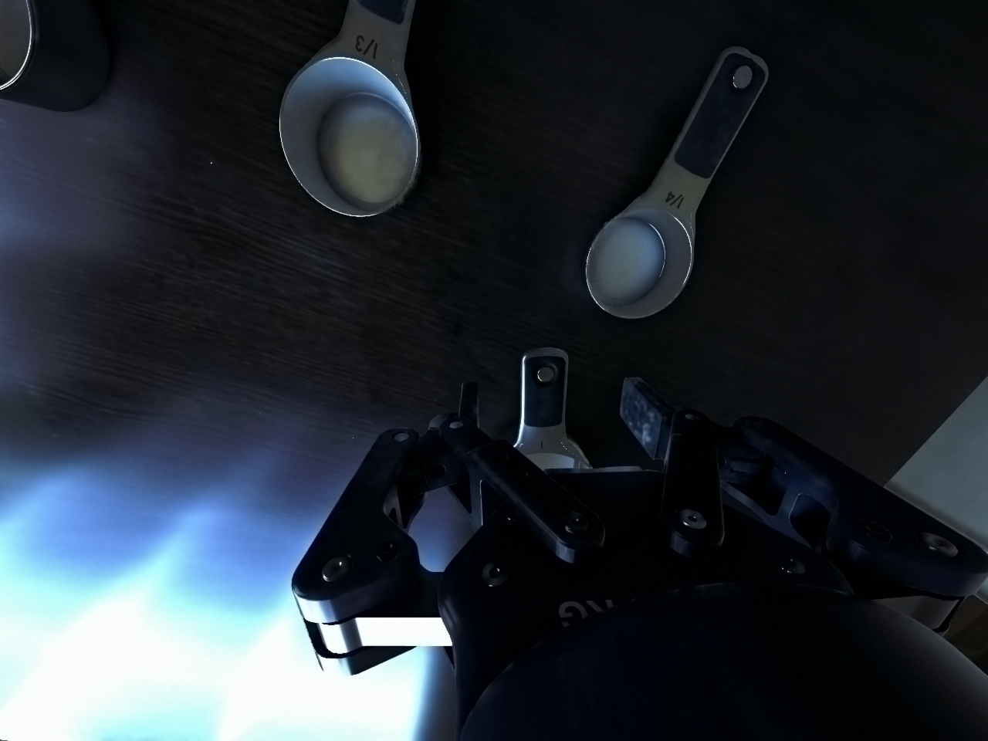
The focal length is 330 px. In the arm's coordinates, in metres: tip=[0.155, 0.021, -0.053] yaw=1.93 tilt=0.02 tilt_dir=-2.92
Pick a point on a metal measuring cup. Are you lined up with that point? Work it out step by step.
Metal measuring cup: pixel (374, 167)
Spot straight below the gripper: (543, 381)
Gap right in the picture ≈ -0.090 m
Gap up in the picture ≈ 0.112 m
Picture right, in the arm's axes = (cos(yaw), sin(yaw)) = (cos(1.93), sin(1.93)) = (-0.352, 0.936)
Picture up, in the arm's axes = (-sin(yaw), cos(yaw)) = (-0.936, -0.352)
Move = gap right · picture right + gap up · picture up = -0.090 · (-0.352, 0.936) + 0.112 · (-0.936, -0.352) = (-0.073, -0.124) m
Target = tip + move = (0.155, 0.021) + (-0.073, -0.124) = (0.082, -0.103) m
Distance to move = √((-0.073)² + (-0.124)²) = 0.144 m
Lined up (within 0.02 m)? 0.144 ≥ 0.02, so no
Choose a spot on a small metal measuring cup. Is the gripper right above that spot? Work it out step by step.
Small metal measuring cup: pixel (637, 262)
Spot straight below the gripper: (543, 381)
Gap right in the picture ≈ 0.064 m
Gap up in the picture ≈ 0.058 m
Picture right, in the arm's axes = (cos(yaw), sin(yaw)) = (cos(1.93), sin(1.93)) = (-0.352, 0.936)
Picture up, in the arm's axes = (-sin(yaw), cos(yaw)) = (-0.936, -0.352)
Move = gap right · picture right + gap up · picture up = 0.064 · (-0.352, 0.936) + 0.058 · (-0.936, -0.352) = (-0.077, 0.039) m
Target = tip + move = (0.155, 0.021) + (-0.077, 0.039) = (0.078, 0.060) m
Distance to move = √((-0.077)² + 0.039²) = 0.086 m
Lined up (within 0.02 m)? 0.086 ≥ 0.02, so no
